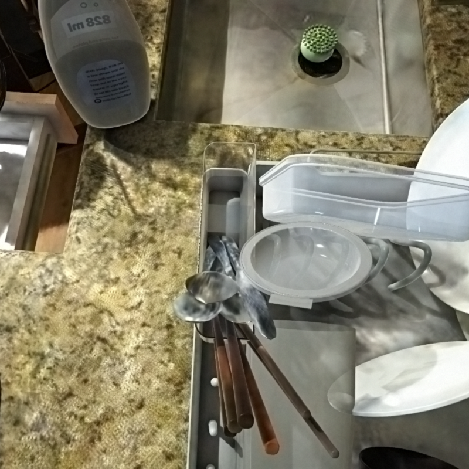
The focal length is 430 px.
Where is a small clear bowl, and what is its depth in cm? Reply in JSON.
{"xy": [325, 270], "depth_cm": 33.2}
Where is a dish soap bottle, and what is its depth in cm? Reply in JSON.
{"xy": [113, 61], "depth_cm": 47.6}
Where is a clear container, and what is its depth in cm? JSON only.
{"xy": [293, 196], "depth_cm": 33.9}
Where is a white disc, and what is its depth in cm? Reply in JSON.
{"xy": [376, 396], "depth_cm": 36.9}
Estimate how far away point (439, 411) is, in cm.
45.6
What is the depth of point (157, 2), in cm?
66.9
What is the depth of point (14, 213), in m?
0.637
